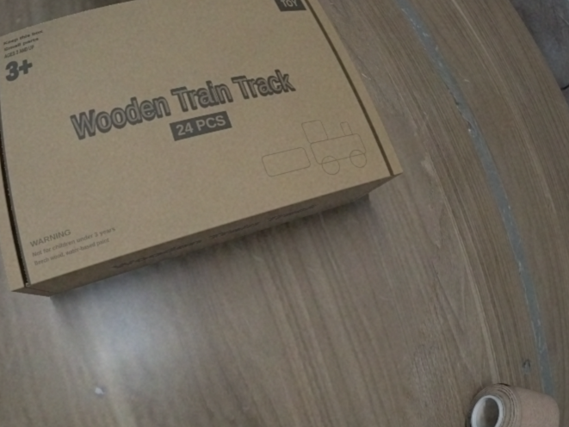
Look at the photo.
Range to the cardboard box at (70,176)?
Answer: ~15.4 cm
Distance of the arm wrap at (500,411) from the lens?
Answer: ~22.5 cm
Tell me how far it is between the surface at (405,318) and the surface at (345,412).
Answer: ~7.9 cm
